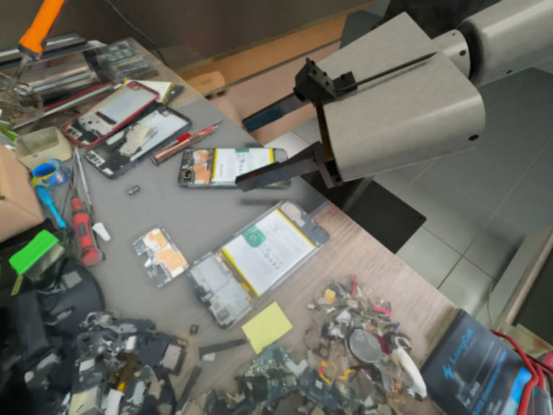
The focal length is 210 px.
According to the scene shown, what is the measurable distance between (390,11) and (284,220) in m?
0.394

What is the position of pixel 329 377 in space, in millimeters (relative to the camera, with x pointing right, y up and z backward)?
(40, -143, -189)

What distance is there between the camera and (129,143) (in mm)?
295

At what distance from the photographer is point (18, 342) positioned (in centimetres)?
14.8

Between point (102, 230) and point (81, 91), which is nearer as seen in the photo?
point (102, 230)

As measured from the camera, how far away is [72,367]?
0.487ft

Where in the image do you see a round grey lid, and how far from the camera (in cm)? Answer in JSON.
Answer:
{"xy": [357, 346], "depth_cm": 20.0}

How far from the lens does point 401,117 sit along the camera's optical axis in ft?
0.539

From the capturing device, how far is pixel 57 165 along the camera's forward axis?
25.6 centimetres

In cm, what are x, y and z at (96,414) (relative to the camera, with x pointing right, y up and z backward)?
(-13.3, -15.1, -13.8)

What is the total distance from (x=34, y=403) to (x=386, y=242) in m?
0.912

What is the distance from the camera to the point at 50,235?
19.4 centimetres

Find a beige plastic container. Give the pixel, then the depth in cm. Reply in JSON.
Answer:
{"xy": [51, 143], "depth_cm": 27.9}

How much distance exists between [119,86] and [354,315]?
20.74 inches

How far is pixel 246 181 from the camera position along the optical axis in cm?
22.9

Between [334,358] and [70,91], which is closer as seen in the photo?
[334,358]

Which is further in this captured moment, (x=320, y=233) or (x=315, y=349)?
(x=320, y=233)

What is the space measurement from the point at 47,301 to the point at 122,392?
108 millimetres

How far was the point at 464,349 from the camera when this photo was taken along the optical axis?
21.7 cm

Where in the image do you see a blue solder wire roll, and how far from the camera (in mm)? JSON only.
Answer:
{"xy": [43, 174], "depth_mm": 248}
